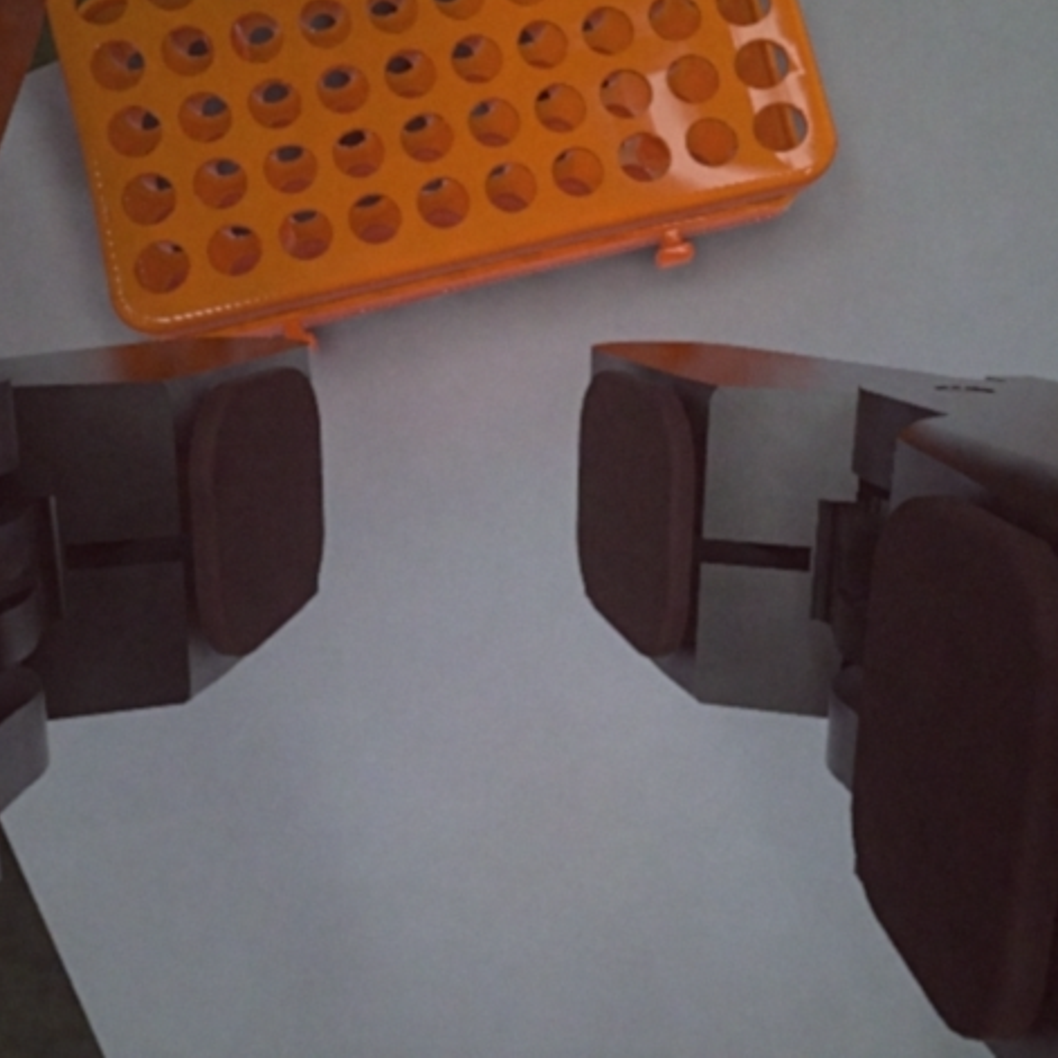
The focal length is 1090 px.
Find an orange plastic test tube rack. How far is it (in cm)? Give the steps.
Pixel: (672, 108)
Edges: (85, 166), (831, 166)
Size in the image = 831 - 85 = 746 px
Physical size: about 23.6 cm
Depth = focal length * physical size / size in the image = 1090 * 23.6 / 746 = 34.5 cm
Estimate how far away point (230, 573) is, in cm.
11.2
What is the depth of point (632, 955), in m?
0.37
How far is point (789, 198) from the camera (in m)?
0.38
